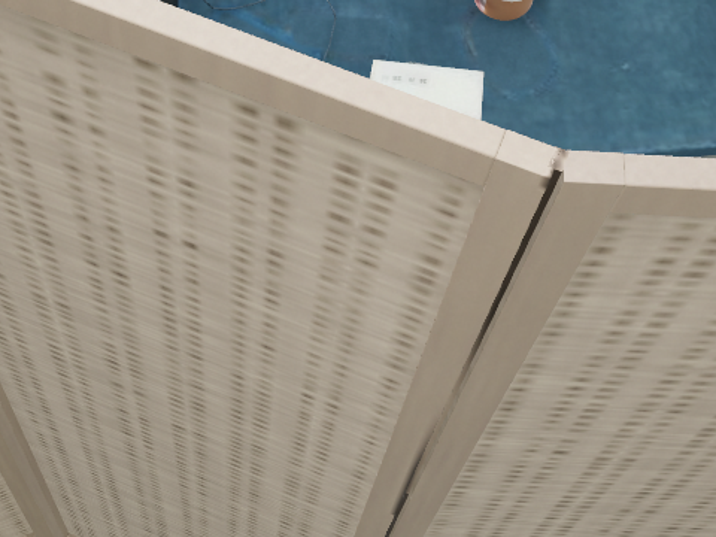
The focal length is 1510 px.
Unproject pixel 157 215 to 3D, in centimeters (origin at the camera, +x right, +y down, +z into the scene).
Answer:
(-13.7, -3.6, 102.8)

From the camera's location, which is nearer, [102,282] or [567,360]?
[567,360]

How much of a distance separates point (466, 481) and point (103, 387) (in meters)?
0.372

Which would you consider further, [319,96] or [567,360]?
[567,360]

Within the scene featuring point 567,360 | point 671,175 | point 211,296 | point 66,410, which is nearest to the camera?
point 671,175

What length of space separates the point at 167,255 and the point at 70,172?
107 millimetres

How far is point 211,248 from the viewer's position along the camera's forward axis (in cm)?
104.4

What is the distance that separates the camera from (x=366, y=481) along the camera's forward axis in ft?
4.642

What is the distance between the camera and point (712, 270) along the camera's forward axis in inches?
35.12

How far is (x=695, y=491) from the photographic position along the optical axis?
136.2 centimetres

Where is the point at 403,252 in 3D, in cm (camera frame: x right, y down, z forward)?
(2.8, -1.0, 93.3)

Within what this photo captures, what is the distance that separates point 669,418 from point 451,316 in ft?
0.921

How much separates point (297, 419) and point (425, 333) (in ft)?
1.044

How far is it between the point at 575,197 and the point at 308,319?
361mm

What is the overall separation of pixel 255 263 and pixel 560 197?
0.315 metres

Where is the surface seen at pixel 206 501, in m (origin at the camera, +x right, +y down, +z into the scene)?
(-0.175, 0.270, 1.743)

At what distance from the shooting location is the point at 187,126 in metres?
0.888

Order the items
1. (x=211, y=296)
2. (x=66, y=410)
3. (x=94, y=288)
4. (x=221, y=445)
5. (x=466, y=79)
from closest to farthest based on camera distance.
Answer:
(x=211, y=296), (x=94, y=288), (x=221, y=445), (x=66, y=410), (x=466, y=79)

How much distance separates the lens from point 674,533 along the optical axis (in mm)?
1515

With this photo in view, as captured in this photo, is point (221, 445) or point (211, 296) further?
point (221, 445)

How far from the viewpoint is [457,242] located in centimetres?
89.2

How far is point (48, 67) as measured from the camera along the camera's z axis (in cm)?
88.8

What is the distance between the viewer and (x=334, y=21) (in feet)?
6.235
